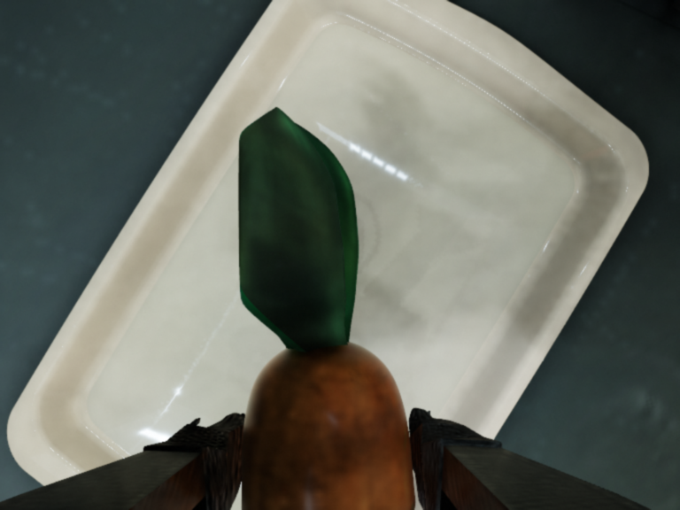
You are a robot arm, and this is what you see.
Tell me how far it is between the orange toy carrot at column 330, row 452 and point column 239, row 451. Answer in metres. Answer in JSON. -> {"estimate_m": 0.031}
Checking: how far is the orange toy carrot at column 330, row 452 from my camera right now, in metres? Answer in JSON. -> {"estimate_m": 0.092}
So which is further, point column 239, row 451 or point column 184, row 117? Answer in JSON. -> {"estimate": "point column 184, row 117"}
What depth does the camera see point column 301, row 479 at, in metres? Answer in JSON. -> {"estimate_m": 0.093}
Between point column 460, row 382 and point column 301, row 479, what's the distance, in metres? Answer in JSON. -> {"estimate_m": 0.102}
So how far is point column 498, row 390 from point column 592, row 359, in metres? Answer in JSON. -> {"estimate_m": 0.042}
